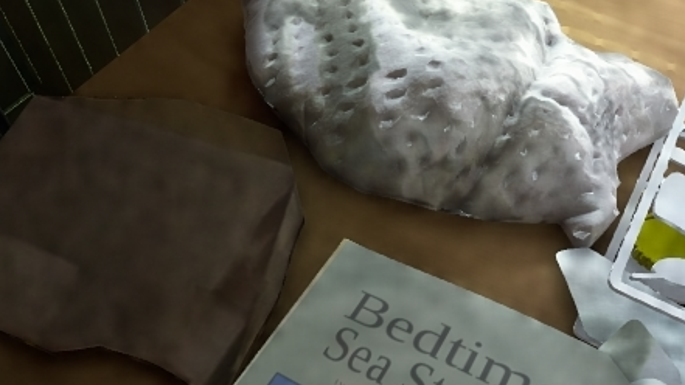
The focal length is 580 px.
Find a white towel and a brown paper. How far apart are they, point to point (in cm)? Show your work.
White towel: pixel (399, 50), depth ≈ 29.0 cm
Brown paper: pixel (171, 284), depth ≈ 26.3 cm
Difference across the image ≈ 15.7 cm
Depth difference = 29.0 − 26.3 = 2.7 cm
Total distance = √(difference across the image² + depth difference²) = √(15.7² + 2.7²) = 15.9 cm
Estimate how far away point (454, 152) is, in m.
0.279
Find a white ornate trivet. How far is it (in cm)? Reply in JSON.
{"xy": [681, 216], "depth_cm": 24.0}
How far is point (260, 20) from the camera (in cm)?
33.9
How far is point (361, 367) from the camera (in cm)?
22.0
